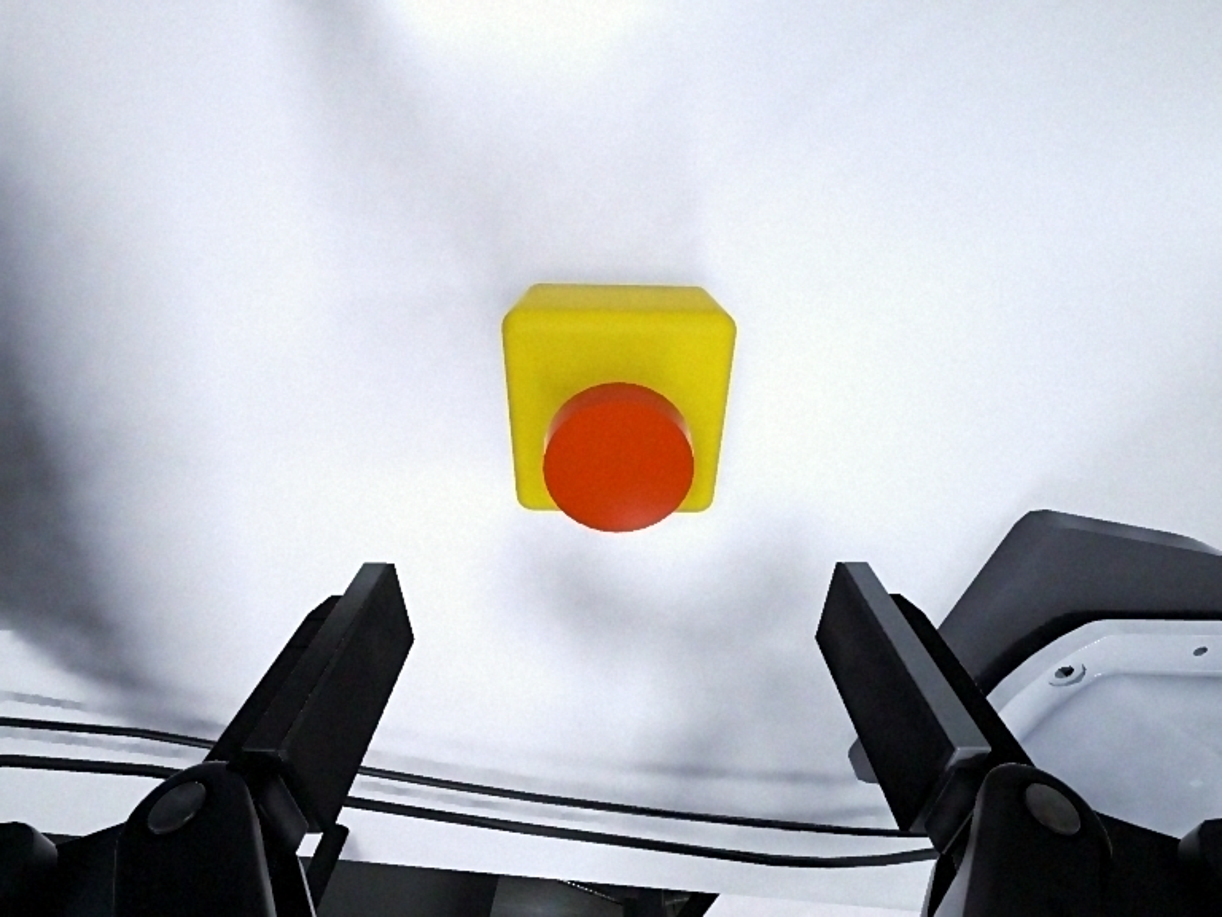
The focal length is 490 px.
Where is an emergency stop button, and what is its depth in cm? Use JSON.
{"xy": [649, 365], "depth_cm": 14.5}
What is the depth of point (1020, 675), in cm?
24.3
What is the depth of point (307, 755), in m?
0.068
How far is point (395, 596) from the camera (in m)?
0.096
